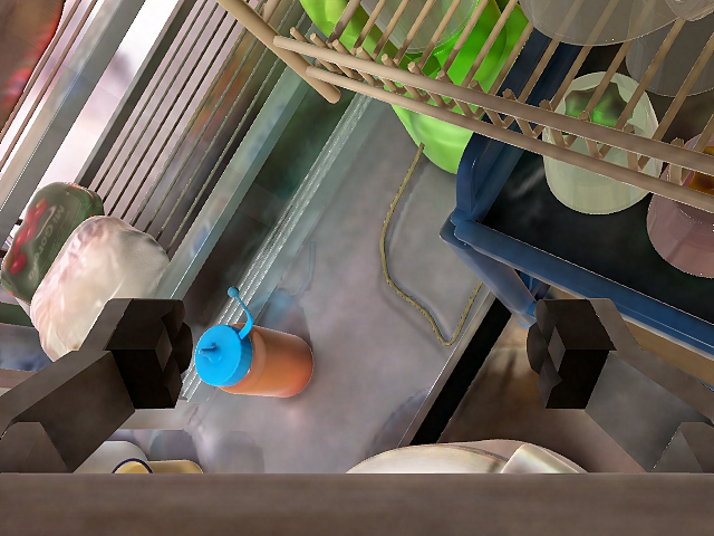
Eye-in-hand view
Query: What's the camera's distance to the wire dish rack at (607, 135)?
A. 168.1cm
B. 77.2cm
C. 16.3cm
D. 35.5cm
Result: C
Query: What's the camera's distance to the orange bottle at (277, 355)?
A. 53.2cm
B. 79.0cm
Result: A
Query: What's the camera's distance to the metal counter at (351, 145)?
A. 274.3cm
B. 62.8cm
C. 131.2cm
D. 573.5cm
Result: B
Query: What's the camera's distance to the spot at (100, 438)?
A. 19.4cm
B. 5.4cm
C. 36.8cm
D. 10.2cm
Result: D
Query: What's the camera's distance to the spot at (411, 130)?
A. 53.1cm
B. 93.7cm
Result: A
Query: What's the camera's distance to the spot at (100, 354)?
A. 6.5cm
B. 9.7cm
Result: B
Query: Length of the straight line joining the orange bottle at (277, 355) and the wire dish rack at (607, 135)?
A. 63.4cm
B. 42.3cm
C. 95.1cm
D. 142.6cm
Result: B
